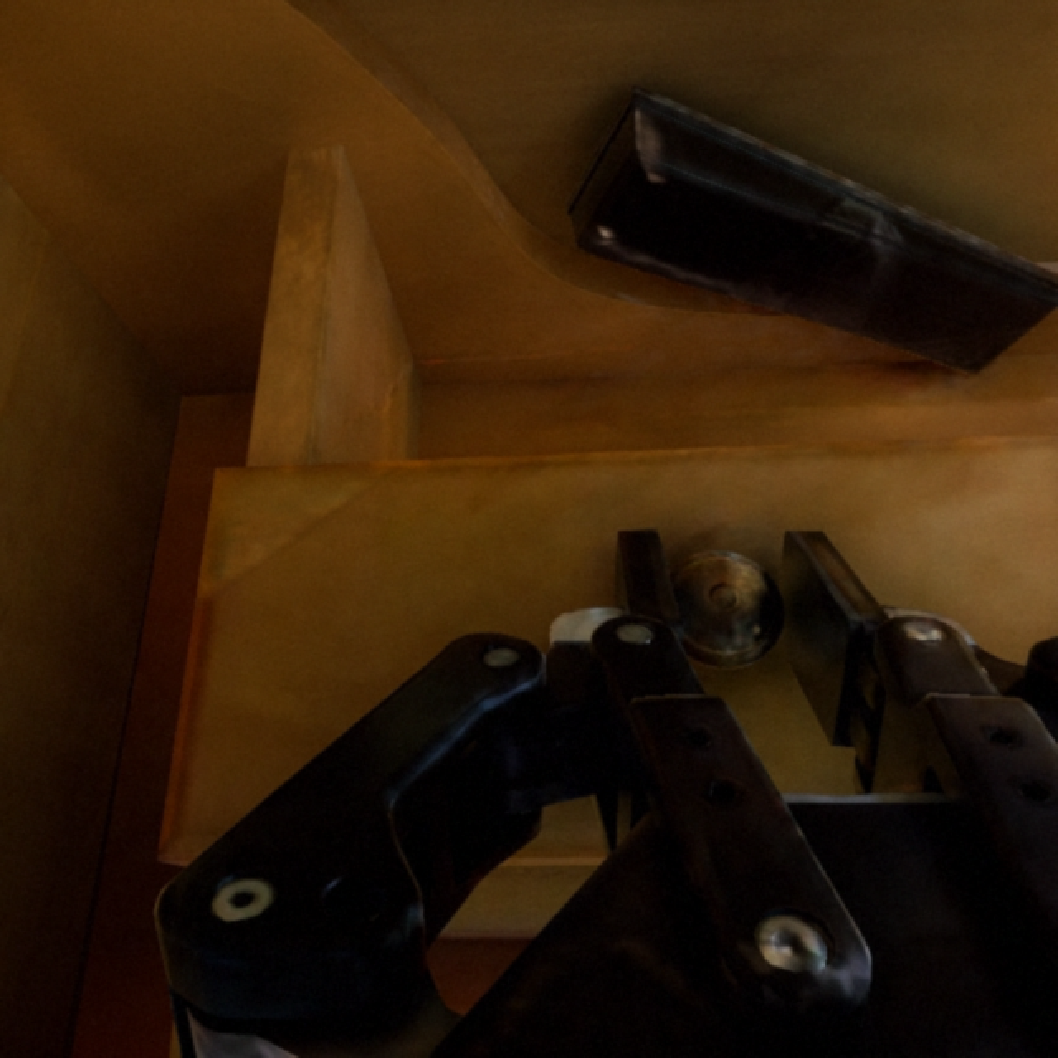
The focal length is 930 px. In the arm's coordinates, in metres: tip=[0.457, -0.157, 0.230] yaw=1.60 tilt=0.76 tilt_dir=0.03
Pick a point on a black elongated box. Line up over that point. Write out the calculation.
Black elongated box: at (714, 174)
Spot straight below the gripper: above the image
Gap right in the image ≈ 0.024 m
Gap up in the image ≈ -0.067 m
Image right, in the arm's axes = (cos(yaw), sin(yaw)) = (cos(1.60), sin(1.60)) = (-0.029, 1.000)
Image up, in the arm's axes = (-sin(yaw), cos(yaw)) = (-1.000, -0.029)
Move = gap right × image right + gap up × image up = 0.024 × (-0.029, 1.000) + (-0.067) × (-1.000, -0.029) = (0.066, 0.026) m
Target = tip + move = (0.457, -0.157) + (0.066, 0.026) = (0.523, -0.131) m
Distance to move = √(0.066² + 0.026²) = 0.071 m
Lined up to begin with (within 0.02 m)? 0.071 ≥ 0.02, so no
